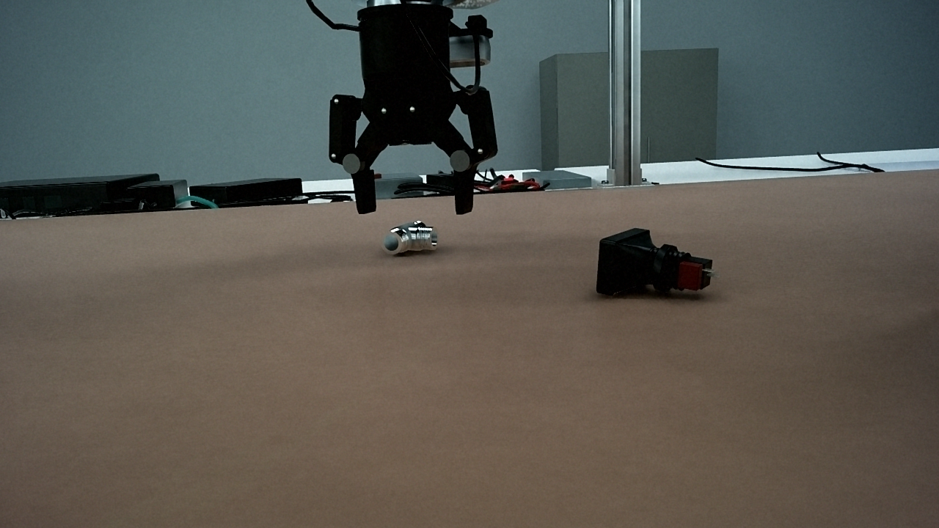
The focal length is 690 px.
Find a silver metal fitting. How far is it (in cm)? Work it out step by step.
Pixel: (407, 236)
Endpoints: (380, 240), (438, 234)
Span in the image = sqrt((438 - 380)^2 + (240 - 234)^2) = 58 px
Physical span ≈ 5.2 cm
Depth = focal length * physical span / span in the image = 690 * 5.2 / 58 = 61.9 cm
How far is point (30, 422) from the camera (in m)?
0.272
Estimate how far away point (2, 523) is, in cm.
19.9
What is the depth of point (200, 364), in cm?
33.1
